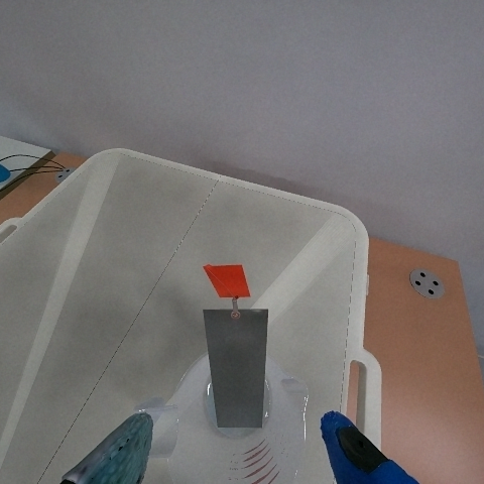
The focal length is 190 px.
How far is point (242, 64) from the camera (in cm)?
34.1
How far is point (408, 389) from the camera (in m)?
0.39
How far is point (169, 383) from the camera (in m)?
0.21
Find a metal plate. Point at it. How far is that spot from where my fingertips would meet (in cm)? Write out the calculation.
Where the fingertips would meet: pixel (237, 401), depth ≈ 8.7 cm
Metal plate: pixel (228, 335), depth ≈ 13.5 cm
Forward = object depth - fingertip depth = 13.5 - 8.7 = 4.8 cm
Right of the fingertips ≈ -0.7 cm
Down from the fingertips ≈ -0.7 cm
Distance = sqrt(forward^2 + right^2 + down^2) = sqrt(4.8^2 + (-0.7)^2 + (-0.7)^2) = 4.9 cm
